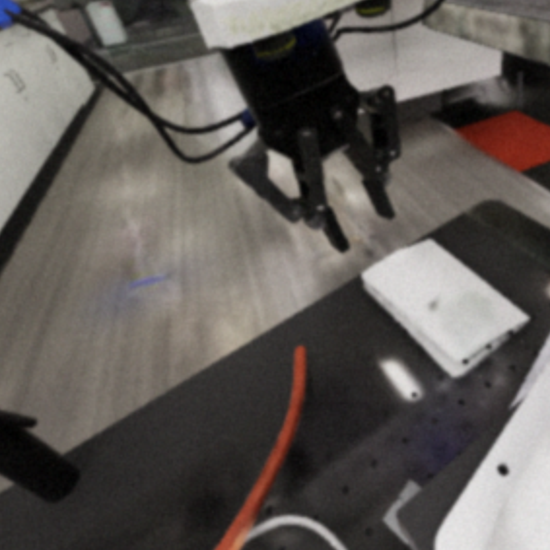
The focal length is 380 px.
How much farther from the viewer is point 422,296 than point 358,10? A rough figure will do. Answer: The gap is 19 centimeters.
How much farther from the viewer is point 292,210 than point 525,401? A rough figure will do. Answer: The gap is 6 centimeters.
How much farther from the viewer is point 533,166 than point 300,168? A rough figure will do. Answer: The gap is 133 centimeters.
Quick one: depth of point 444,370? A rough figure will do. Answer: Close to 33 centimeters.
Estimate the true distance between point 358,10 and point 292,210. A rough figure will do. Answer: Estimated: 14 centimeters.
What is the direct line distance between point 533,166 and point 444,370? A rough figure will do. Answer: Looks like 190 centimeters.
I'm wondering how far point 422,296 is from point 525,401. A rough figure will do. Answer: ~16 centimeters
